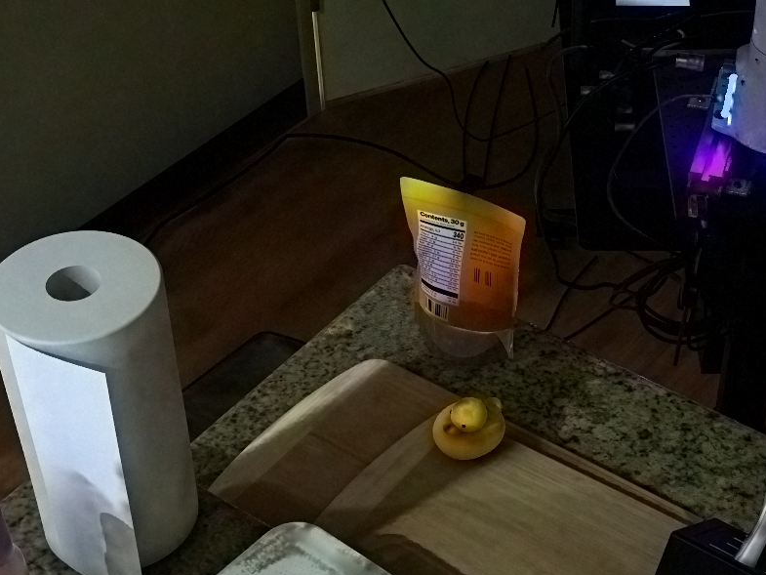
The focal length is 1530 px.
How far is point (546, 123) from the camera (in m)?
3.529
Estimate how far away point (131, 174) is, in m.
3.073
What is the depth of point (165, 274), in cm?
308.4
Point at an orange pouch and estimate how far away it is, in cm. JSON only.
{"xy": [453, 253], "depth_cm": 165.2}
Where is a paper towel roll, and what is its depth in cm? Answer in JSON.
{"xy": [91, 418], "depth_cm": 116.9}
